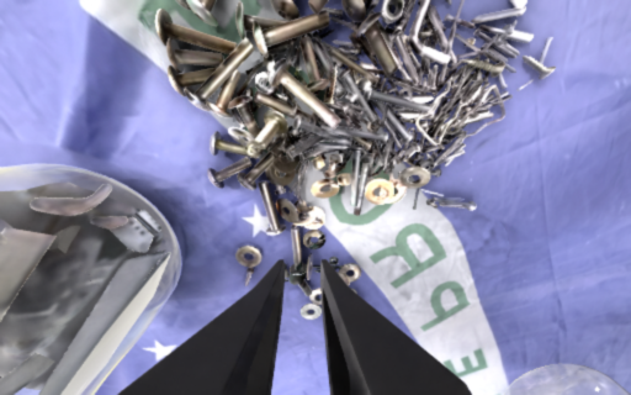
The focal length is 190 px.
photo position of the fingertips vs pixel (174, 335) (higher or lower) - higher
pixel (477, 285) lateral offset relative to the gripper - right 135mm
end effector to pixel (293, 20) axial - 14mm
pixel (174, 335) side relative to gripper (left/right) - left
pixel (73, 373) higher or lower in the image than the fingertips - lower
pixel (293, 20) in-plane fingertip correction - left 1mm; up 116mm
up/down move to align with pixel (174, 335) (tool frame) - down 86mm
